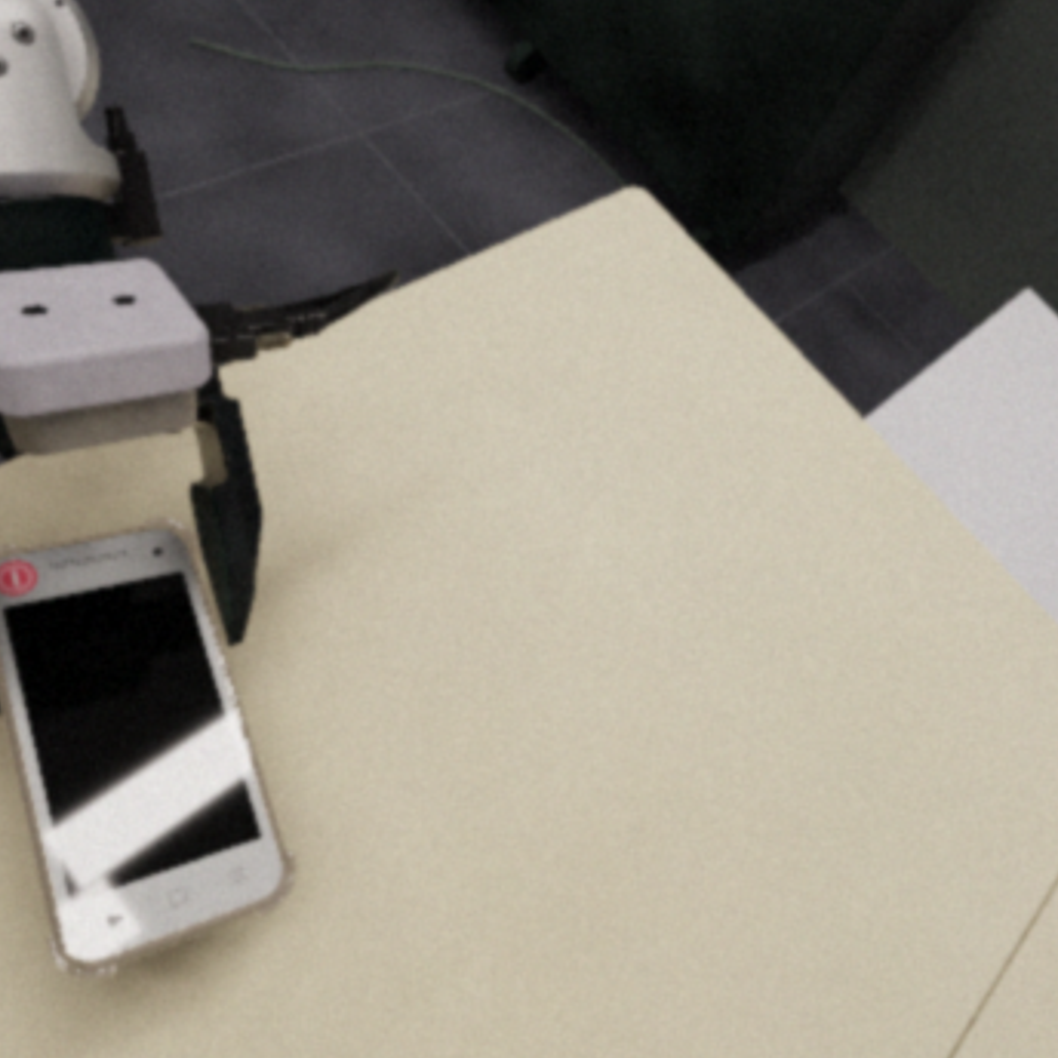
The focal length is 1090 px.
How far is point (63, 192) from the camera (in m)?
0.302
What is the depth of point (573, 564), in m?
0.474
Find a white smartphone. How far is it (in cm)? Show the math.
Position in the image: (121, 878)
Endpoints: (91, 535), (179, 940)
Apparent size = √((179 - 91)² + (940 - 535)²) = 414 px
True size ≈ 12.6 cm
Distance = focal length × true size / apparent size = 1090 × 12.6 / 414 = 33.2 cm
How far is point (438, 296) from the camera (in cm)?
52.1
